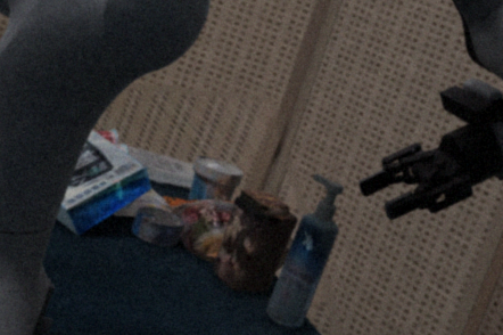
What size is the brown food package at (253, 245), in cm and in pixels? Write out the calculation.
Real size ≈ 12.7 cm
Edges: (239, 290), (271, 193)
Size in pixels = √((271 - 239)² + (290 - 193)²) = 102 px
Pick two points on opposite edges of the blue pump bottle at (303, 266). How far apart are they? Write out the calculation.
Real size ≈ 13.3 cm
Edges: (281, 324), (321, 220)
Size in pixels = √((321 - 281)² + (324 - 220)²) = 111 px
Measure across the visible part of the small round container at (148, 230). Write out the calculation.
Real size ≈ 6.5 cm
Edges: (134, 218), (180, 234)
Size in pixels = √((180 - 134)² + (234 - 218)²) = 49 px
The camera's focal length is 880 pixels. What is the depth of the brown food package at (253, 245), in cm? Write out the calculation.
Depth = focal length · real size / size in pixels = 880 · 12.7 / 102 = 109.6 cm
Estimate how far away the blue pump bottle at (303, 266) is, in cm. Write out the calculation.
Depth = focal length · real size / size in pixels = 880 · 13.3 / 111 = 105.4 cm
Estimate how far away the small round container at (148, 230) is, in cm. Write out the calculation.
Depth = focal length · real size / size in pixels = 880 · 6.5 / 49 = 116.7 cm
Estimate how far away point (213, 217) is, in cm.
119.3
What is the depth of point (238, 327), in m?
1.000
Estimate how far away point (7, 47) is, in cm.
59.6
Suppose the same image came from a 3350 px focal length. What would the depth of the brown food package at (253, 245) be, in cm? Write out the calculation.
Depth = focal length · real size / size in pixels = 3350 · 12.7 / 102 = 417.1 cm
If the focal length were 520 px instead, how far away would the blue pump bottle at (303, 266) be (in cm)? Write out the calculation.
Depth = focal length · real size / size in pixels = 520 · 13.3 / 111 = 62.3 cm
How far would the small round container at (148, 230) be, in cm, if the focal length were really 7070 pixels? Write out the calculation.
Depth = focal length · real size / size in pixels = 7070 · 6.5 / 49 = 937.9 cm
